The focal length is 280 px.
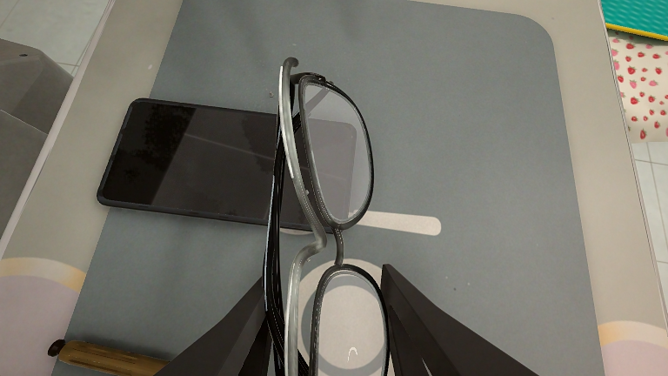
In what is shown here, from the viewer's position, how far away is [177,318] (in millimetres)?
158

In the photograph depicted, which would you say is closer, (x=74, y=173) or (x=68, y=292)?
(x=68, y=292)

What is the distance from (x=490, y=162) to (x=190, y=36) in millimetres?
241

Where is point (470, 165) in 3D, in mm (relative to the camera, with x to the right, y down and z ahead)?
(93, -15, 193)

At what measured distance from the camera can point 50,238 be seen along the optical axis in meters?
0.171

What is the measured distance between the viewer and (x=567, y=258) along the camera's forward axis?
0.176 m

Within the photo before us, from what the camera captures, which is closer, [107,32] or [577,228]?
[577,228]

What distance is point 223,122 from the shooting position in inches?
7.32

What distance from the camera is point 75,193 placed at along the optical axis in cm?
18.0

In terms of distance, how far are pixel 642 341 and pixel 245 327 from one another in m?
0.229

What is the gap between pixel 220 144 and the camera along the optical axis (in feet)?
0.595

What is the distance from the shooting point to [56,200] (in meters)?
0.178

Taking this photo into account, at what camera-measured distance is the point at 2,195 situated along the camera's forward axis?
1.126 feet

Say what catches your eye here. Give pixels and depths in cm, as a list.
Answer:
- gold precision screwdriver (80, 355): 14.2 cm
- black mobile phone (211, 180): 17.4 cm
- black framed glasses (346, 150): 11.0 cm

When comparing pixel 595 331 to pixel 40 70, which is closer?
pixel 595 331

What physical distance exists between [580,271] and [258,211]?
20.0 centimetres

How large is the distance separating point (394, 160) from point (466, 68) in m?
0.099

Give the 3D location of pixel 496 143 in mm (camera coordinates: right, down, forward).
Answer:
(114, -32, 199)
